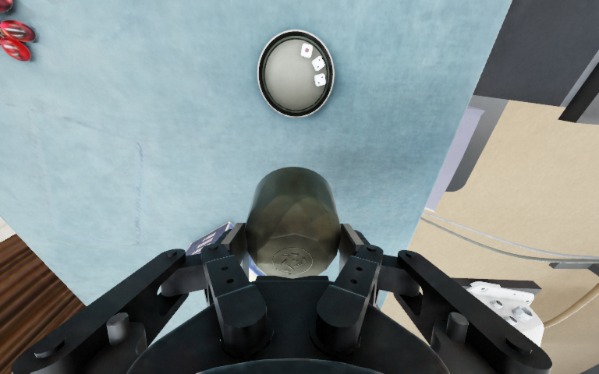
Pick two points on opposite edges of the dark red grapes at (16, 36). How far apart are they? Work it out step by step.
True span ≈ 3.7 cm
Endpoints: (11, 57), (20, 21)
Span in pixels = sqrt((20 - 11)^2 + (57 - 21)^2) = 37 px
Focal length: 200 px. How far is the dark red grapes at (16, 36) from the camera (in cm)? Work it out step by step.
Depth = focal length * true span / span in pixels = 200 * 3.7 / 37 = 20.0 cm
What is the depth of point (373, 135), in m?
0.265
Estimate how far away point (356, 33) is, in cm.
20.9
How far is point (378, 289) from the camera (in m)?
0.104
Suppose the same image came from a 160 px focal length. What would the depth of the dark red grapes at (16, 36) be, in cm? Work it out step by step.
Depth = focal length * true span / span in pixels = 160 * 3.7 / 37 = 16.0 cm
